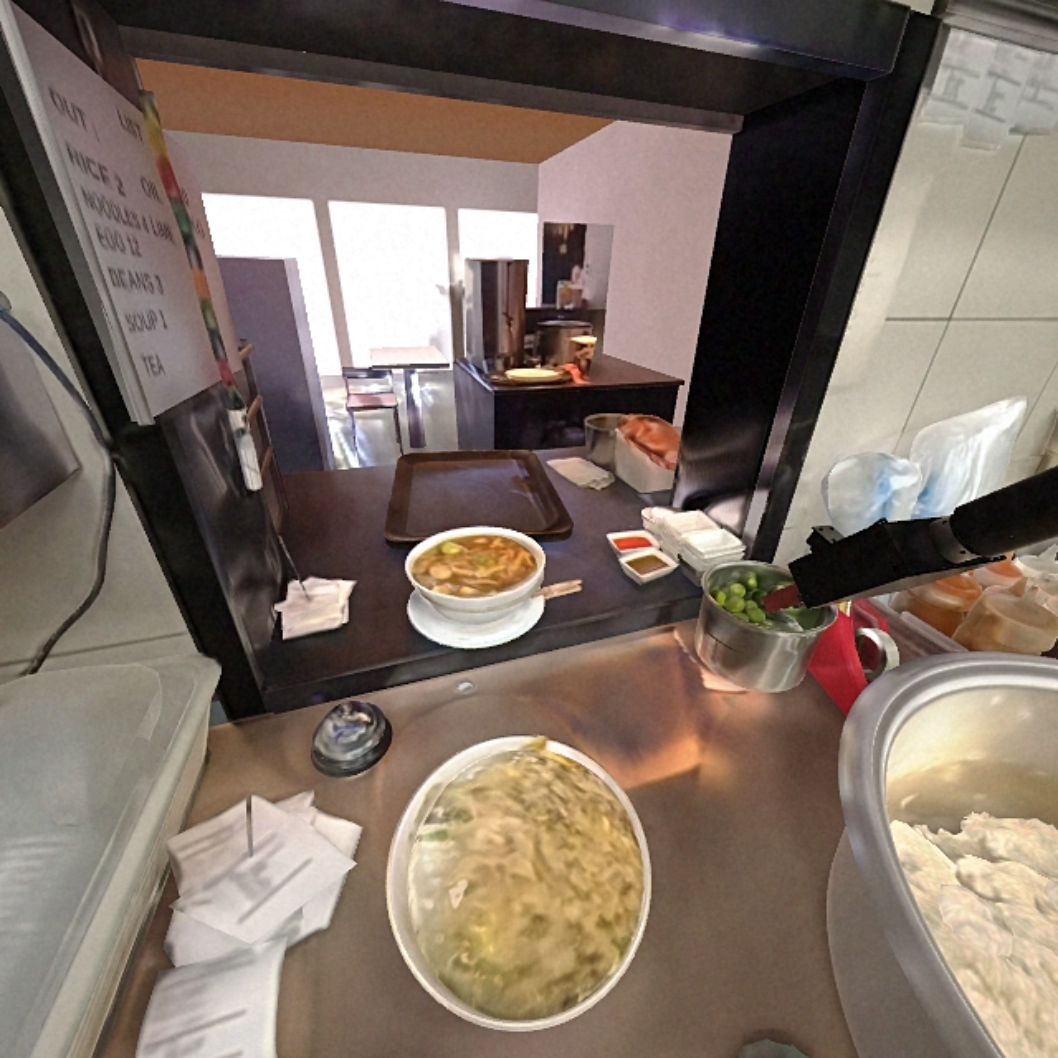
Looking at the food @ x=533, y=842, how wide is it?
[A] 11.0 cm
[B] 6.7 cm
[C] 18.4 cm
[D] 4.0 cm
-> [C]
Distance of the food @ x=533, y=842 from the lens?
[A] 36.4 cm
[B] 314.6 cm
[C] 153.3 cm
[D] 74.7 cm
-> [A]
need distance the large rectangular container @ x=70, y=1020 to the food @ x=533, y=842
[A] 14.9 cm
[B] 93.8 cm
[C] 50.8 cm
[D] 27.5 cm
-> [D]
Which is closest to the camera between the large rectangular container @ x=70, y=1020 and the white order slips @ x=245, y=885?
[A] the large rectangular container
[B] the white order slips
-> [A]
